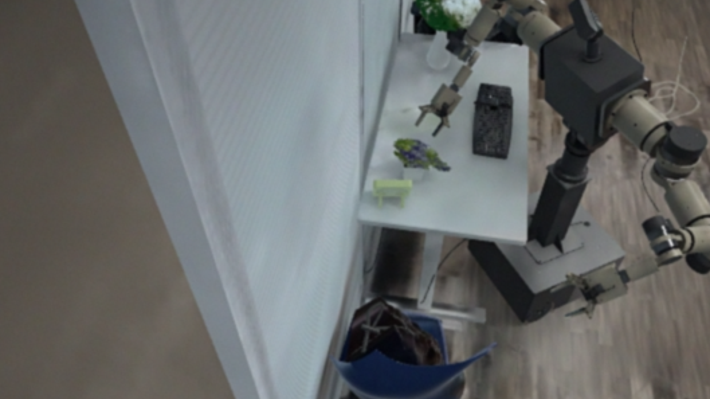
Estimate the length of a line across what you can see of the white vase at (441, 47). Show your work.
Actual size ≈ 14.6 cm
Edge pixels: (434, 68), (446, 35)
Size in pixels = √((446 − 434)² + (68 − 35)²) = 35 px
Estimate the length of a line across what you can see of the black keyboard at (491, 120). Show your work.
Actual size ≈ 15.8 cm
Edge pixels: (474, 120), (512, 122)
Size in pixels = √((512 − 474)² + (122 − 120)²) = 38 px
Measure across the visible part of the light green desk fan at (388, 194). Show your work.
Actual size ≈ 12.9 cm
Edge pixels: (373, 194), (409, 194)
Size in pixels = 409 − 373 = 36 px
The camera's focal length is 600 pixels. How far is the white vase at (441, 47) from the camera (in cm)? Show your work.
Depth = focal length × actual size / size in pixels = 600 × 14.6 / 35 = 250.3 cm
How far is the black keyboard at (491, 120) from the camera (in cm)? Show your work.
Depth = focal length × actual size / size in pixels = 600 × 15.8 / 38 = 249.5 cm
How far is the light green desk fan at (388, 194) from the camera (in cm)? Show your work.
Depth = focal length × actual size / size in pixels = 600 × 12.9 / 36 = 215.0 cm
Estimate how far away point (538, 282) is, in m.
2.584
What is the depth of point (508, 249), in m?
2.694
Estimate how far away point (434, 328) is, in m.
2.359
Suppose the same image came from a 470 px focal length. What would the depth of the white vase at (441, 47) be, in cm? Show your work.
Depth = focal length × actual size / size in pixels = 470 × 14.6 / 35 = 196.1 cm
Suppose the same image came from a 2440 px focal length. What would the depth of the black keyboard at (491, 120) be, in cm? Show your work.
Depth = focal length × actual size / size in pixels = 2440 × 15.8 / 38 = 1014.5 cm
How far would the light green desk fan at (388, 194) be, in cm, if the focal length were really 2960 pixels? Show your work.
Depth = focal length × actual size / size in pixels = 2960 × 12.9 / 36 = 1060.7 cm
